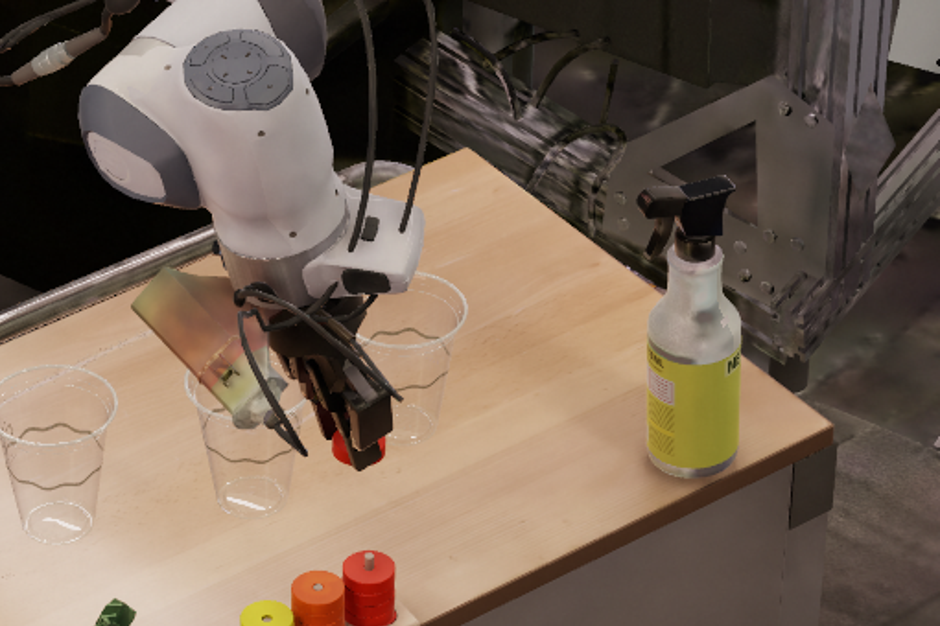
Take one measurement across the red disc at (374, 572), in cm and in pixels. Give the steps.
Real size ≈ 3.7 cm
Edges: (342, 572), (396, 572)
Size in pixels = 396 − 342 = 54 px
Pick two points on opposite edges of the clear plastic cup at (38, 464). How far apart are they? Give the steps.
Real size ≈ 12.3 cm
Edges: (25, 532), (59, 364)
Size in pixels = √((59 − 25)² + (532 − 364)²) = 171 px
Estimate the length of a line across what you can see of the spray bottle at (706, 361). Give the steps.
Real size ≈ 6.7 cm
Edges: (647, 361), (740, 361)
Size in pixels = 740 − 647 = 93 px
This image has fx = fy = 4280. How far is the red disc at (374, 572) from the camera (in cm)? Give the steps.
Distance from the camera = focal length × real size ÷ size in pixels = 4280 × 3.7 ÷ 54 = 293.3 cm
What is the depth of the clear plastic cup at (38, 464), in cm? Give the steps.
Distance from the camera = focal length × real size ÷ size in pixels = 4280 × 12.3 ÷ 171 = 307.9 cm
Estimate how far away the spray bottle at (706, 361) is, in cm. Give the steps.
Distance from the camera = focal length × real size ÷ size in pixels = 4280 × 6.7 ÷ 93 = 308.3 cm
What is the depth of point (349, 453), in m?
2.908
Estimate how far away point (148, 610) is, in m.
3.011
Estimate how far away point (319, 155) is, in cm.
271.3
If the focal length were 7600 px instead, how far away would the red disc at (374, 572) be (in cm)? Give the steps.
Distance from the camera = focal length × real size ÷ size in pixels = 7600 × 3.7 ÷ 54 = 520.7 cm
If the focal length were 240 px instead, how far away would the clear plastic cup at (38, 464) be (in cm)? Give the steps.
Distance from the camera = focal length × real size ÷ size in pixels = 240 × 12.3 ÷ 171 = 17.3 cm
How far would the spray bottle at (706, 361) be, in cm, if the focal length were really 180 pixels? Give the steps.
Distance from the camera = focal length × real size ÷ size in pixels = 180 × 6.7 ÷ 93 = 13.0 cm
